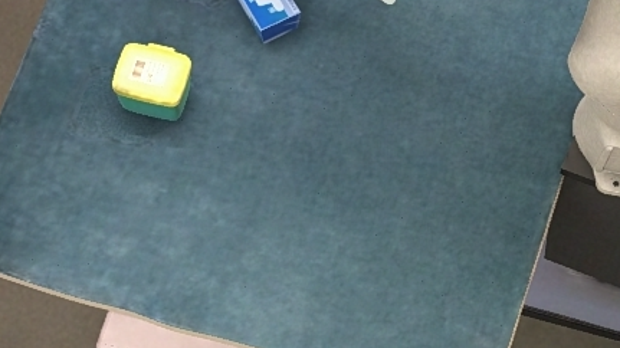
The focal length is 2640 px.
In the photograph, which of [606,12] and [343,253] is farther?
[343,253]

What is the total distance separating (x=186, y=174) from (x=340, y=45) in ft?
0.868

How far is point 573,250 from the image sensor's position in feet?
11.693

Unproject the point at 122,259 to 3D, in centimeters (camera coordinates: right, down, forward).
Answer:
(-23.3, 10.7, 328.9)

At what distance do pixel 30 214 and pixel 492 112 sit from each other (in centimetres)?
59.8

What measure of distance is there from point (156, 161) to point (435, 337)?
16.62 inches

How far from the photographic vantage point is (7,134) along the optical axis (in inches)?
132.39

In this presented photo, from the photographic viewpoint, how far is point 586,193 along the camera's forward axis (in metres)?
3.377

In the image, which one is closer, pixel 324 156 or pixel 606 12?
pixel 606 12

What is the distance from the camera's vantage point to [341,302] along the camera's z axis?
10.687ft

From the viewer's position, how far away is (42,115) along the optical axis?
3.372m

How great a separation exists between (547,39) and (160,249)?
56.7 cm

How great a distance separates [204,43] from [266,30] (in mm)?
86

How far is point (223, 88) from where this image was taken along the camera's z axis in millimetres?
3379

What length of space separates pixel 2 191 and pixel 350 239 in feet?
1.460

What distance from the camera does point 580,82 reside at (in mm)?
2982

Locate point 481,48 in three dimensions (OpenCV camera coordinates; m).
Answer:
(0.219, -0.161, 3.390)

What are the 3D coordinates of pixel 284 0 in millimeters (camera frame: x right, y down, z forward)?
(-33, -222, 3386)

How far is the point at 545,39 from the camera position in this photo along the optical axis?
3.392 meters

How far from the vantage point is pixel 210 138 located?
335.1 cm
